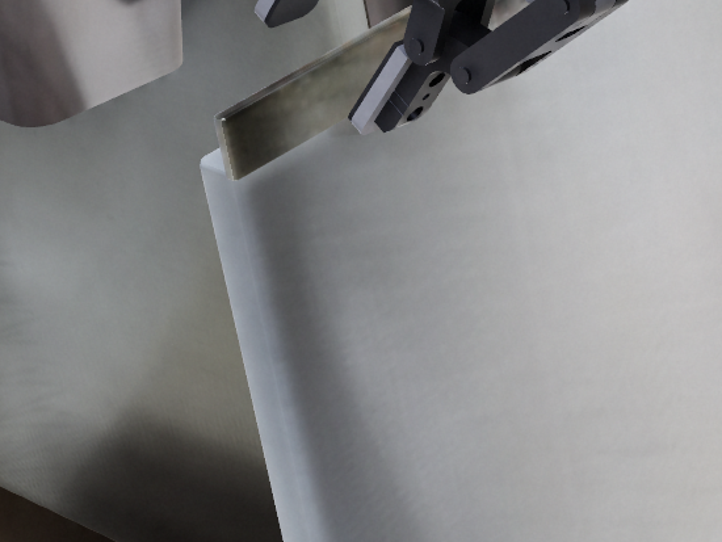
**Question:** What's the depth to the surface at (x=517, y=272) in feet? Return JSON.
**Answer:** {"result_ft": 4.0}

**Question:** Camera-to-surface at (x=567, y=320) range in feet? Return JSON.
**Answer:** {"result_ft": 4.1}

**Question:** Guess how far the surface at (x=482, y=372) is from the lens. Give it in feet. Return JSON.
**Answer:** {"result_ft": 4.0}

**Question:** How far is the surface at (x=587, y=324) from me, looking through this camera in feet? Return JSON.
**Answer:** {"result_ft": 4.1}

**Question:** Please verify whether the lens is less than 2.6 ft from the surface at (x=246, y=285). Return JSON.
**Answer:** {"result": false}

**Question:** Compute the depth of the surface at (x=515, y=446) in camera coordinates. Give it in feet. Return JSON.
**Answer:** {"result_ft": 4.1}

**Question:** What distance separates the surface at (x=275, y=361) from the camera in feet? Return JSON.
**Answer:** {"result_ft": 3.8}

